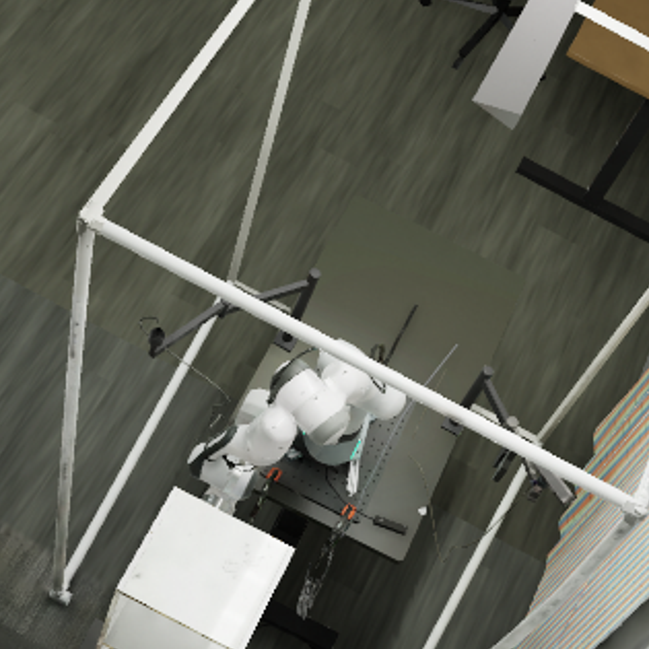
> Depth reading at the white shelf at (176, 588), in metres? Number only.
3.40
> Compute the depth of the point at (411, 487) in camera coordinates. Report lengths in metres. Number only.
4.30
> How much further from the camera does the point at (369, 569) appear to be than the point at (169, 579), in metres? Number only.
1.73
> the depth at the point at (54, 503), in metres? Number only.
4.97
